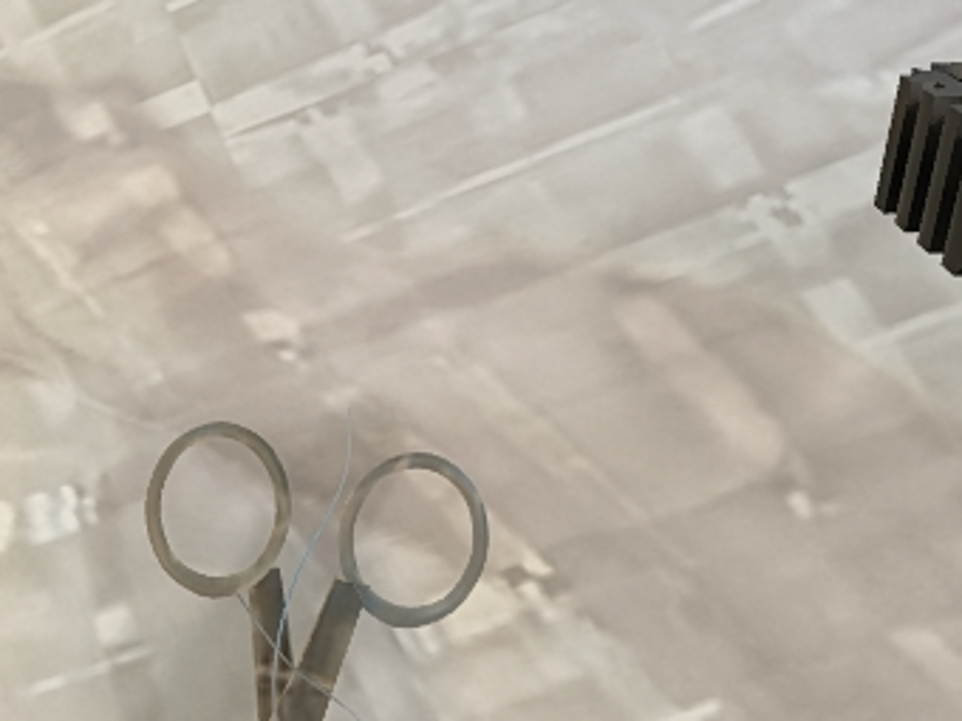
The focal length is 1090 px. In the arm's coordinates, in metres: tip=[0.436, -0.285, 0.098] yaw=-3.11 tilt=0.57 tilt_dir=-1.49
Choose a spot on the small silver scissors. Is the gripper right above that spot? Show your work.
Small silver scissors: at (275, 688)
Where the gripper would land: (376, 244)
Offset right in the image: about -0.016 m
Offset up in the image: about -0.067 m
Image right, in the arm's axes = (cos(yaw), sin(yaw)) = (cos(-3.11), sin(-3.11)) = (-1.000, -0.032)
Image up, in the arm's axes = (-sin(yaw), cos(yaw)) = (0.032, -1.000)
Move = offset right * image right + offset up * image up = -0.016 * (-1.000, -0.032) + (-0.067) * (0.032, -1.000) = (0.014, 0.068) m
Goal = tip + move = (0.436, -0.285) + (0.014, 0.068) = (0.450, -0.217) m
Distance to move = sqrt(0.014^2 + 0.068^2) = 0.069 m
Lined up (within 0.02 m)? 0.069 >= 0.02, so no
